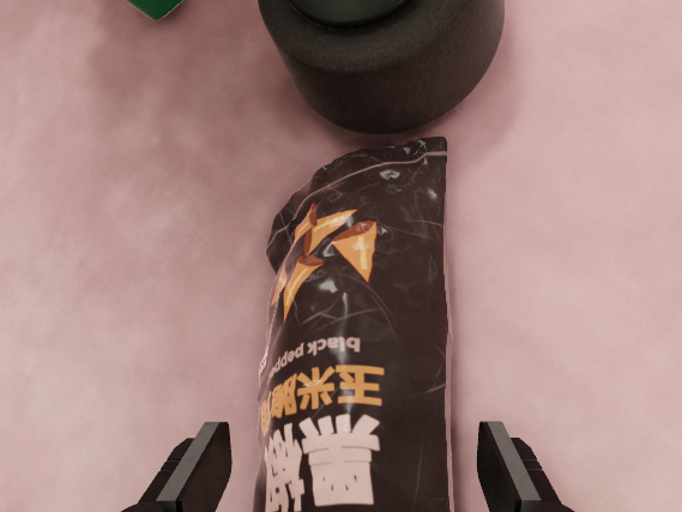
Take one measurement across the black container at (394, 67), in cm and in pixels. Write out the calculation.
Real size ≈ 8.1 cm
Edges: (285, 67), (489, 67)
Apparent size = 489 - 285 = 204 px
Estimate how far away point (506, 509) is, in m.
0.12
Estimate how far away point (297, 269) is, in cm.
16.4
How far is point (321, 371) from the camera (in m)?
0.15
